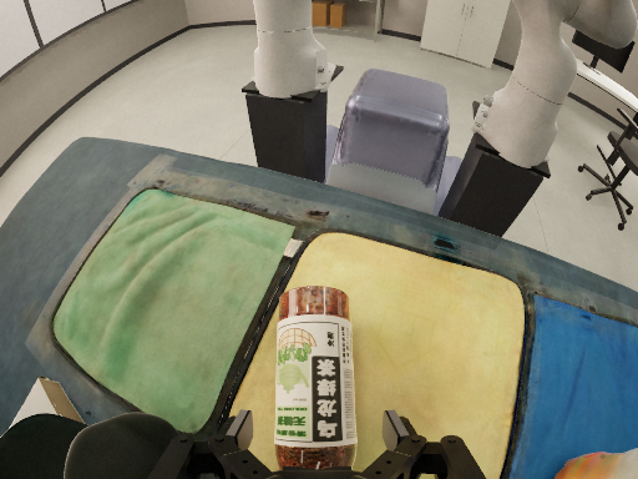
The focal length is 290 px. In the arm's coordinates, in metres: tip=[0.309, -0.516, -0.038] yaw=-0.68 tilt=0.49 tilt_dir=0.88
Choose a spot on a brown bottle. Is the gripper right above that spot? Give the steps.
Brown bottle: at (308, 356)
Where the gripper would land: (317, 420)
Offset right in the picture ≈ -0.007 m
Offset up in the picture ≈ 0.050 m
Picture right, in the arm's axes = (cos(yaw), sin(yaw)) = (cos(-0.68), sin(-0.68)) = (0.778, -0.629)
Picture up, in the arm's axes = (-sin(yaw), cos(yaw)) = (0.629, 0.778)
Move = offset right * picture right + offset up * picture up = -0.007 * (0.778, -0.629) + 0.050 * (0.629, 0.778) = (0.026, 0.043) m
Goal = tip + move = (0.309, -0.516) + (0.026, 0.043) = (0.335, -0.473) m
Length of the move = sqrt(0.026^2 + 0.043^2) = 0.050 m
Lined up (within 0.02 m)? 0.050 >= 0.02, so no
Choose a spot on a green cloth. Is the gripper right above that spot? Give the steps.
Green cloth: at (181, 265)
Where the gripper would land: (317, 420)
Offset right in the picture ≈ -0.164 m
Offset up in the picture ≈ 0.162 m
Picture right, in the arm's axes = (cos(yaw), sin(yaw)) = (cos(-0.68), sin(-0.68)) = (0.778, -0.629)
Picture up, in the arm's axes = (-sin(yaw), cos(yaw)) = (0.629, 0.778)
Move = offset right * picture right + offset up * picture up = -0.164 * (0.778, -0.629) + 0.162 * (0.629, 0.778) = (-0.026, 0.229) m
Goal = tip + move = (0.309, -0.516) + (-0.026, 0.229) = (0.283, -0.287) m
Length of the move = sqrt((-0.026)^2 + 0.229^2) = 0.230 m
Lined up (within 0.02 m)? 0.230 >= 0.02, so no
